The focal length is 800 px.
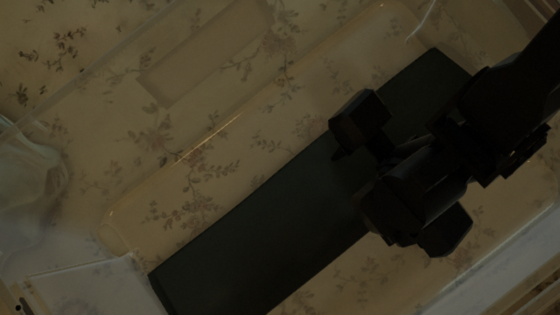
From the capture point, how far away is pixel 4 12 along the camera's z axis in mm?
1008

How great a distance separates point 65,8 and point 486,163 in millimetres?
581

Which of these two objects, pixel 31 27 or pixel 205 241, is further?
pixel 31 27

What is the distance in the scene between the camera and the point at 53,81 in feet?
3.210

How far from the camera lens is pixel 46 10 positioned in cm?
100.1

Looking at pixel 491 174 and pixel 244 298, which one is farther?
pixel 244 298

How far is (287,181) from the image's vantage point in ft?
3.017

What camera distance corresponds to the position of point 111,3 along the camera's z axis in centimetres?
99.2

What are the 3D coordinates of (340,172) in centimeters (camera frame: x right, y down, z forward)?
(6.9, 1.7, 89.7)

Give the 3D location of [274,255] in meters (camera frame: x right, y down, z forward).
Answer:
(-0.006, 0.108, 0.877)

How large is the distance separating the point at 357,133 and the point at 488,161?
0.153m

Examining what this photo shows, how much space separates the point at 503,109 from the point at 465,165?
0.197ft

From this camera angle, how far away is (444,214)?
818mm

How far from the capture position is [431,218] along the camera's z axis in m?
0.679

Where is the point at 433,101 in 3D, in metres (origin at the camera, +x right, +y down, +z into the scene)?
(0.174, -0.064, 0.901)

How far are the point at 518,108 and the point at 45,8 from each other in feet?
2.042

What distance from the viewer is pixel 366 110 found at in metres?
0.799

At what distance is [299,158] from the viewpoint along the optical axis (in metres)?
0.929

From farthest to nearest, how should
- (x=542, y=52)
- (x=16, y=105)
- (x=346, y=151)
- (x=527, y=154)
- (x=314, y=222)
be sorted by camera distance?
(x=16, y=105) → (x=314, y=222) → (x=346, y=151) → (x=527, y=154) → (x=542, y=52)

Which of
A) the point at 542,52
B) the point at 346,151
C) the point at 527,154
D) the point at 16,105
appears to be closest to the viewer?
the point at 542,52

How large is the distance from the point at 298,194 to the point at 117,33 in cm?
30.6

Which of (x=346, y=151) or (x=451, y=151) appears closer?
(x=451, y=151)

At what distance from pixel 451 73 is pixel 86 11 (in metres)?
0.455
